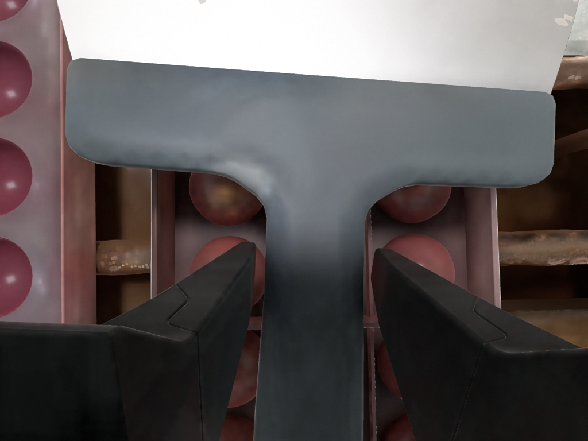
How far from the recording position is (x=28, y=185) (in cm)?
16.4

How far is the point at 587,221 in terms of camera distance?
0.33m

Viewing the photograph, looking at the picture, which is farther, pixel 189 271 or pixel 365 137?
pixel 189 271

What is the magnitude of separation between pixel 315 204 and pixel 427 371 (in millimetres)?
48

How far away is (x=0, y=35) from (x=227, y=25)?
0.343 feet

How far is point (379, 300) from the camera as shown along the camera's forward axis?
0.10m

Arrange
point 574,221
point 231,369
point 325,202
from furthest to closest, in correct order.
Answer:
point 574,221, point 325,202, point 231,369

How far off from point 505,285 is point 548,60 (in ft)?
0.85

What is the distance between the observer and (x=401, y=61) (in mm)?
114

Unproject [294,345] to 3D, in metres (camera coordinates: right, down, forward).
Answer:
(0.000, 0.032, 0.097)

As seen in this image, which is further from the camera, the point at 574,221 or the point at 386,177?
the point at 574,221

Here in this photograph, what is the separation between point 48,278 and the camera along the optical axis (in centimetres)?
14.5

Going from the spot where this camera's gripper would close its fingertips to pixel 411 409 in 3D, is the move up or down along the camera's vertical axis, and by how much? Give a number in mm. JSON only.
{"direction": "down", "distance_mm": 28}

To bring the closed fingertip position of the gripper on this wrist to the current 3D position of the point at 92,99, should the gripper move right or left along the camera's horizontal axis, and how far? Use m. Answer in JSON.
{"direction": "left", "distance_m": 0.058}

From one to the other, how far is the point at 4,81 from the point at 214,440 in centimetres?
17.4

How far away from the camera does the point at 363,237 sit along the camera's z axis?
105 millimetres

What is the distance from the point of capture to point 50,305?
14.5cm

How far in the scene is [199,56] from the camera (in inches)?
4.33

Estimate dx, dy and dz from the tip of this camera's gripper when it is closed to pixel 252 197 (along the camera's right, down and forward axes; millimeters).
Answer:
(-21, -21, 49)

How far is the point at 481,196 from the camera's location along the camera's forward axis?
0.510 ft

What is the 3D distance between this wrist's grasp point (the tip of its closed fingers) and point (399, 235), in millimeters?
73

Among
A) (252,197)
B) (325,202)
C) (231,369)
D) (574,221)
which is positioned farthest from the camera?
(574,221)

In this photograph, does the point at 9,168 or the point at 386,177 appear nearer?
the point at 386,177

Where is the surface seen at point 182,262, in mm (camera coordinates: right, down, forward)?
(-49, 18, 167)

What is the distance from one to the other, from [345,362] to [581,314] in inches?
7.41

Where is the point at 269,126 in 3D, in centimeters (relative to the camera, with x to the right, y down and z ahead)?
(-0.7, -2.6, 10.6)

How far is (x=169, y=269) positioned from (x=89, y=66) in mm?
83
